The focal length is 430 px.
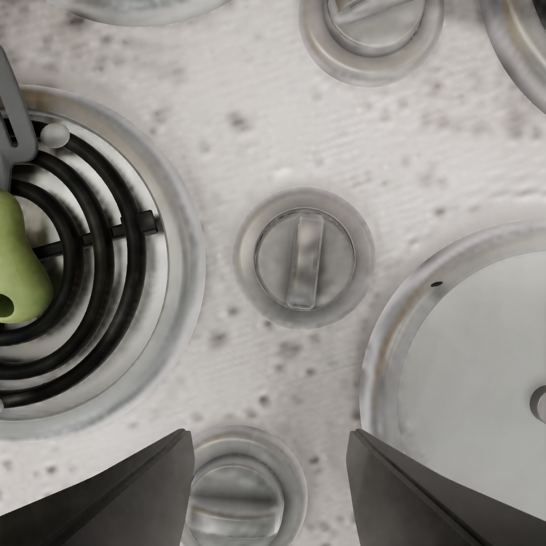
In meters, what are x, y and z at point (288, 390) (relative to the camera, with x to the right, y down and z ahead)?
(0.006, 0.045, 0.167)

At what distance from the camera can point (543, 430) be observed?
0.16m

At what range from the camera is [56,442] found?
0.17 m

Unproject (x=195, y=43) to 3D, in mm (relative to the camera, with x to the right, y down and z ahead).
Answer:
(-29, -88, 166)

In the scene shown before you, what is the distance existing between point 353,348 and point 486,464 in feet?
0.21

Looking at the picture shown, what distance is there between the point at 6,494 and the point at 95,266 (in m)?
0.10

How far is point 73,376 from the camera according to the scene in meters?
0.15

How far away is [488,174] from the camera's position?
164 millimetres

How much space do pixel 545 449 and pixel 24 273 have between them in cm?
19.2

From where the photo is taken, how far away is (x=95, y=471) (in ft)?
0.55

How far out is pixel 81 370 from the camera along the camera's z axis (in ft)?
0.49

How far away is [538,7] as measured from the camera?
15.7 centimetres

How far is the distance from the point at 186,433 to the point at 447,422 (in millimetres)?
108

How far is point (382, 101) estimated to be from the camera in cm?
16.5
